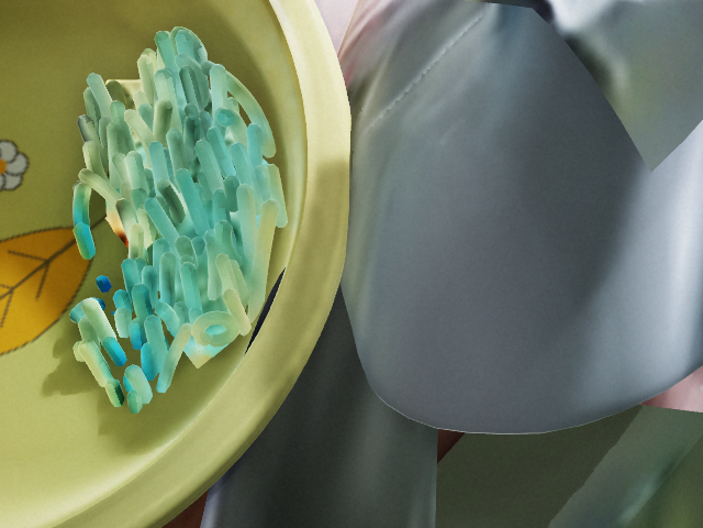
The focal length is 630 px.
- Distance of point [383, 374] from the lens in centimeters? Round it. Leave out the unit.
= 17
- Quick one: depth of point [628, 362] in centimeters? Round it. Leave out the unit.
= 16
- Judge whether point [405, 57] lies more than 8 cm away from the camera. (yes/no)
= Yes
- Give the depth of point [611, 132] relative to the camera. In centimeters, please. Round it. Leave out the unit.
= 16
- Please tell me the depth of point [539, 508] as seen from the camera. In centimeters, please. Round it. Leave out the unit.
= 18
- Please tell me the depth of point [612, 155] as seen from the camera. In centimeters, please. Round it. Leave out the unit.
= 16
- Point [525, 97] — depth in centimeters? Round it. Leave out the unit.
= 16
